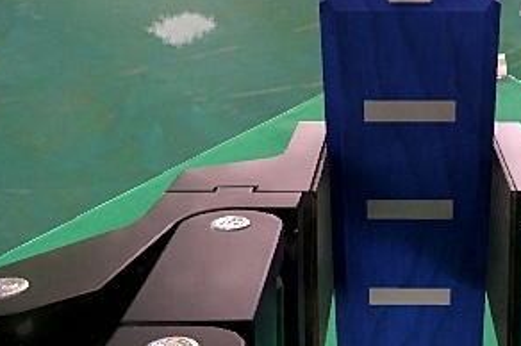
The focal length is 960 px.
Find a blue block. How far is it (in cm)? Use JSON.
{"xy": [404, 120], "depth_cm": 11.7}
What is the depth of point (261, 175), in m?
0.108
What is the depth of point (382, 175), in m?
0.121
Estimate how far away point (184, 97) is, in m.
1.819
